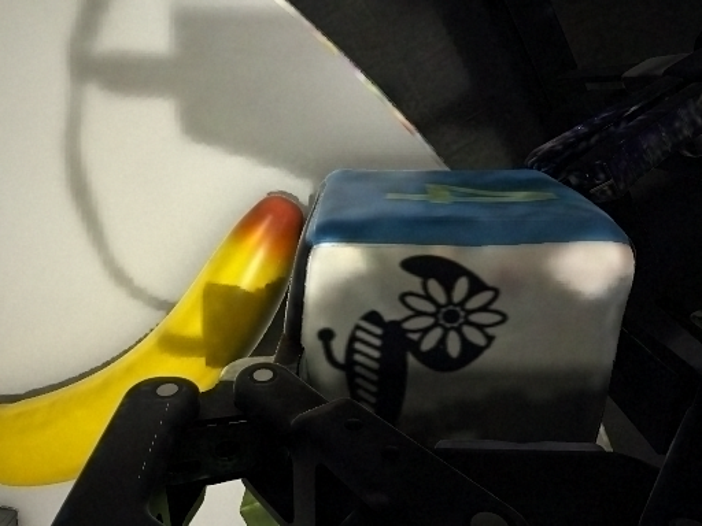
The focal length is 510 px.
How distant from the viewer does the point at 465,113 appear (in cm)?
89.1

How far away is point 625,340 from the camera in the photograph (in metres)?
0.137

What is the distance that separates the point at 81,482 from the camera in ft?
0.249

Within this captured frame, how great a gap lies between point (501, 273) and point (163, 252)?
138 mm

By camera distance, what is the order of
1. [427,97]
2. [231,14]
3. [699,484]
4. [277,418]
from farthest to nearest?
[427,97], [231,14], [277,418], [699,484]

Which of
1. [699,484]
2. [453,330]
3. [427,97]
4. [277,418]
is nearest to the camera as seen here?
[699,484]

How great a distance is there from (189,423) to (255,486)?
0.072ft

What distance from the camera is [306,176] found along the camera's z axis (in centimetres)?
18.9

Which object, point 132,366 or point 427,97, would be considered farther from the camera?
point 427,97

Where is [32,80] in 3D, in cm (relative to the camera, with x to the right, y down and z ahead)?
(-11.3, -6.5, 17.9)

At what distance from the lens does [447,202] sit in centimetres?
13.9

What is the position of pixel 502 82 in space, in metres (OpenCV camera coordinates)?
(0.262, -0.312, 0.875)

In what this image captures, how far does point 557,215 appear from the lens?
0.119 m

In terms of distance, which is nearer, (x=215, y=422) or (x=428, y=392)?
(x=215, y=422)

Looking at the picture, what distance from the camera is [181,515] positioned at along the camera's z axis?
9.9 cm

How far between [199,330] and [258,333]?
0.81 inches

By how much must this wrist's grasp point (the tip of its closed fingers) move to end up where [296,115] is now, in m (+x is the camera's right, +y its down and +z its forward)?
(-0.051, -0.072, 0.017)

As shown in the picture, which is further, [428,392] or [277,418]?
[428,392]

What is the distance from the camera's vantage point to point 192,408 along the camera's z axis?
9.8cm

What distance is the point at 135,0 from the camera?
17.1 cm

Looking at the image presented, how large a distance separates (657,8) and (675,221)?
374mm

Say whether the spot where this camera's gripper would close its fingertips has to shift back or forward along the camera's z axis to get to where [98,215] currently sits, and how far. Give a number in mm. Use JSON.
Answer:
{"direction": "forward", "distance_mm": 29}

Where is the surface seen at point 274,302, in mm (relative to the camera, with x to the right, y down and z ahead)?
(-27, 14, 180)

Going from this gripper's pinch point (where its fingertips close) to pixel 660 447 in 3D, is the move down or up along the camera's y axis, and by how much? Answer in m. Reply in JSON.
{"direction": "down", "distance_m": 0.025}

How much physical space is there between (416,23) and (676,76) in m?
0.688

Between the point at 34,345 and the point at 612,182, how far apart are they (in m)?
0.246

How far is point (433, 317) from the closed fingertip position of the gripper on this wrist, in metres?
0.049
